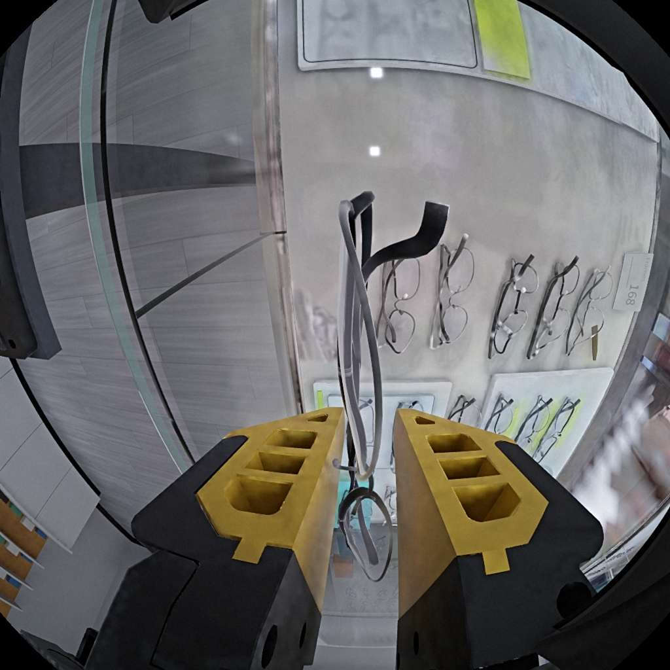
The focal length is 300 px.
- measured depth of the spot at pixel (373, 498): 7.8 cm
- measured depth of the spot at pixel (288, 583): 2.9 cm
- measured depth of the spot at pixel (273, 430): 7.1 cm
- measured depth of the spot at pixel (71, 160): 12.0 cm
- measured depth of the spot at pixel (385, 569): 6.6 cm
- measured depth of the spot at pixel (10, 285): 8.6 cm
